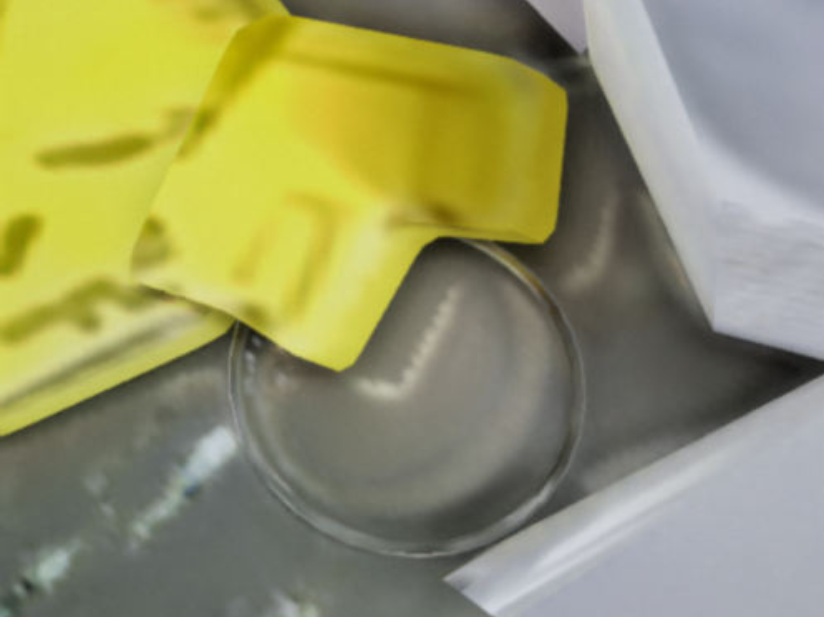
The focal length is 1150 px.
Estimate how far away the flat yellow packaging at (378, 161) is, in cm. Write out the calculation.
Physical size ≈ 6.6 cm
Opposite edges: (290, 353), (433, 43)
Size in pixels = √((433 − 290)² + (353 − 43)²) = 341 px
Distance = focal length × physical size ÷ size in pixels = 1150 × 6.6 ÷ 341 = 22.3 cm
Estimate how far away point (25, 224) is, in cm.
21.7
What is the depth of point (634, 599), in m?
0.126
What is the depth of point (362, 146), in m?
0.219
